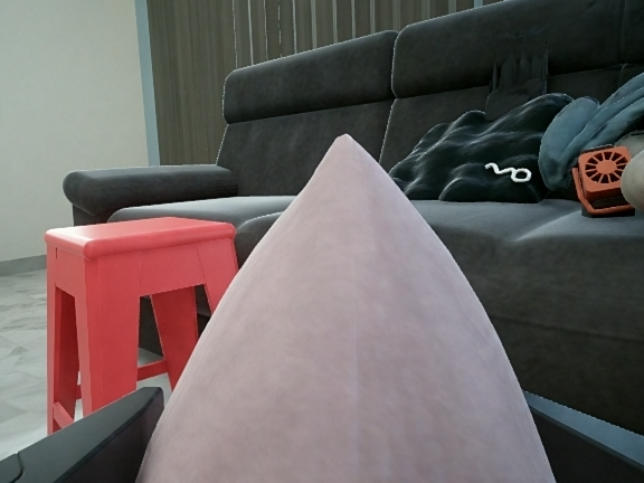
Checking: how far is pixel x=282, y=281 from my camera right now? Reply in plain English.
About 0.063 m from the camera.

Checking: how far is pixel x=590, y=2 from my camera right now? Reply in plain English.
About 1.141 m from the camera.

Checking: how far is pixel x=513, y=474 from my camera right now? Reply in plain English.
About 0.059 m from the camera.

